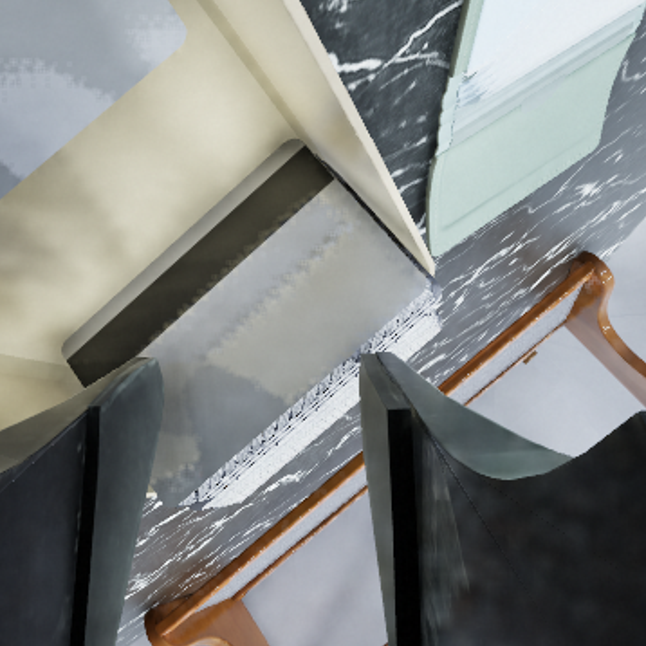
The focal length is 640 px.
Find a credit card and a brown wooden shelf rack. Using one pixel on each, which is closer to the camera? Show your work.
Credit card: pixel (284, 320), depth ≈ 16.0 cm
Brown wooden shelf rack: pixel (240, 641), depth ≈ 64.1 cm
Depths: 16.0 < 64.1
Closer to the camera: credit card
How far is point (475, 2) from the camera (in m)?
0.173
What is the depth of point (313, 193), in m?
0.164
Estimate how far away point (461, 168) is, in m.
0.247
